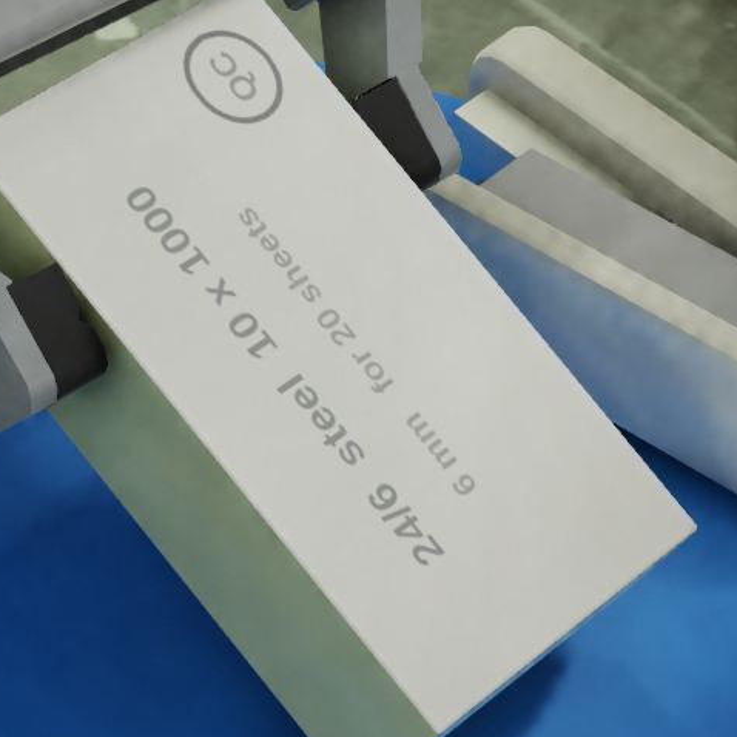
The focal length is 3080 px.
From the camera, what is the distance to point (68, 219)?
44.7 cm

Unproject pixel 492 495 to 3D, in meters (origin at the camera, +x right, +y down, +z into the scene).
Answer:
(0.018, 0.019, 0.454)

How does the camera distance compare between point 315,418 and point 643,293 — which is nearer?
point 315,418

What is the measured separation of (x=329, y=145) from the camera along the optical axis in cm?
47.0

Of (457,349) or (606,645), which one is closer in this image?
(457,349)

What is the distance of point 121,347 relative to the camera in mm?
442

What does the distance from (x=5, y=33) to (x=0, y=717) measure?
109 mm

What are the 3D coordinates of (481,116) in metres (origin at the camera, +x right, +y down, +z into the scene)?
(0.021, -0.046, 0.563)

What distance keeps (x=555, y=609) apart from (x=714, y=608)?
0.200 feet

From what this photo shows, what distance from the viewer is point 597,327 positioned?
52.2cm

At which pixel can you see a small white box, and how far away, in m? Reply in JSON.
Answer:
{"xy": [323, 292], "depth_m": 0.458}

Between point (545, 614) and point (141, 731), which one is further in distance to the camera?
point (141, 731)

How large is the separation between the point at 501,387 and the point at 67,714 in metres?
0.085

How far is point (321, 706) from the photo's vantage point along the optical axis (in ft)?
1.482

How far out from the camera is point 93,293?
0.443 metres

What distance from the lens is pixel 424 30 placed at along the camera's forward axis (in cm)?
64.2

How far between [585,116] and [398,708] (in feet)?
0.501

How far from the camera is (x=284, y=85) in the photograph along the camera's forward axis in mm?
472
